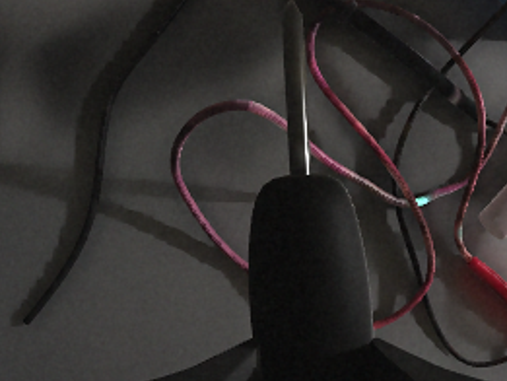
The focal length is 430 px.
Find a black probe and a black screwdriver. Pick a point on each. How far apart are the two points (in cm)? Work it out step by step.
Black probe: pixel (383, 35), depth ≈ 18.1 cm
Black screwdriver: pixel (321, 378), depth ≈ 7.9 cm
Gap in the image plane ≈ 12.0 cm
Depth gap = 18.1 - 7.9 = 10.2 cm
Distance = √(gap in the image plane² + depth gap²) = √(12.0² + 10.2²) = 15.7 cm
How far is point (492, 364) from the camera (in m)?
0.22
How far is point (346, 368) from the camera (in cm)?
8.1
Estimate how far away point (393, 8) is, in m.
0.17
